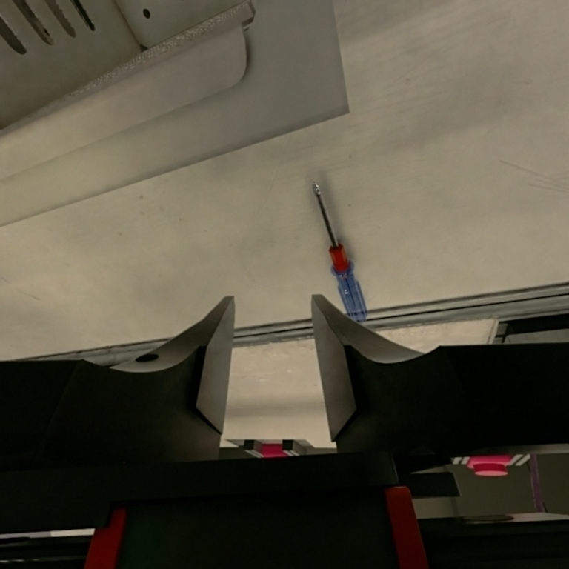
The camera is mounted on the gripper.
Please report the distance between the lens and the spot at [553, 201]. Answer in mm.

197

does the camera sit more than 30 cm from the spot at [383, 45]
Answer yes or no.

no

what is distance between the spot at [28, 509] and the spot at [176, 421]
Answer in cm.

4.6

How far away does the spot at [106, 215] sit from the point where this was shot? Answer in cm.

23.6

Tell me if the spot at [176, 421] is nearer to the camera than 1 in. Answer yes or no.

no

